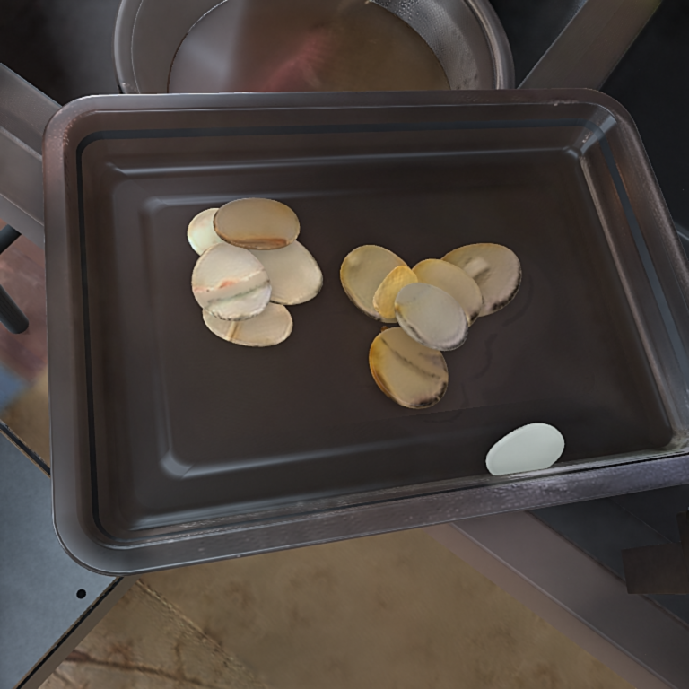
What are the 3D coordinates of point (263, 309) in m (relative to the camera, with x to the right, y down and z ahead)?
(-0.043, -0.019, 0.366)

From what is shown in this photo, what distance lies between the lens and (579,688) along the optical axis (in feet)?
3.816

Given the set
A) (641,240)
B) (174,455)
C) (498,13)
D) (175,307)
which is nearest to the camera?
(174,455)

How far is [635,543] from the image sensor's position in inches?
14.90

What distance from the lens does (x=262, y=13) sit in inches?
28.08

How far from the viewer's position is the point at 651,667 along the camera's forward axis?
1.135 ft

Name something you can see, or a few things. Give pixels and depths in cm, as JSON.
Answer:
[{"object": "potato slice", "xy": [408, 364], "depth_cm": 37.1}, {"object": "vegetable slice", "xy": [236, 283], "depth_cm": 37.0}]

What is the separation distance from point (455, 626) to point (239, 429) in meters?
0.959

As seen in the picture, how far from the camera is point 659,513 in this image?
0.648 meters

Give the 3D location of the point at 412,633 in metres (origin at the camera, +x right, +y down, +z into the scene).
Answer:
(0.114, 0.486, 1.155)

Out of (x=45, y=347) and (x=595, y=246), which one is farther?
(x=45, y=347)

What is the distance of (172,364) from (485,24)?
50.7cm

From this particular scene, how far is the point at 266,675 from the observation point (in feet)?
3.619

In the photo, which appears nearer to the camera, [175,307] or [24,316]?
[175,307]

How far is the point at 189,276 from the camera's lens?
0.376m

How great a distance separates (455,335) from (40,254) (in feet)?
3.596

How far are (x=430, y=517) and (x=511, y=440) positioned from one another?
6.7cm

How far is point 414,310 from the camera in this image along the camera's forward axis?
0.375 metres
